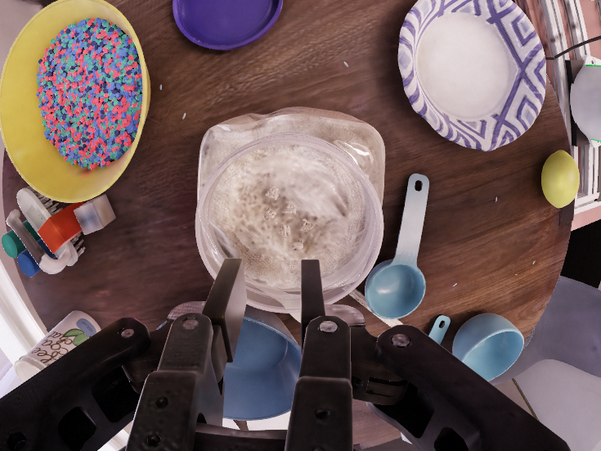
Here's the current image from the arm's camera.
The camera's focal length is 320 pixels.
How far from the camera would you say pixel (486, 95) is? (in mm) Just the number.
251
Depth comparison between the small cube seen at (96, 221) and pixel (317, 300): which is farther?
small cube seen at (96, 221)
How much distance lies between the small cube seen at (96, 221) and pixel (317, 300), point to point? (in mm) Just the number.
275
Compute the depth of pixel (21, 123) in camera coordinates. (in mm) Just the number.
216
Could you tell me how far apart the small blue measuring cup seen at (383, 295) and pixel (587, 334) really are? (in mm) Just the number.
1522
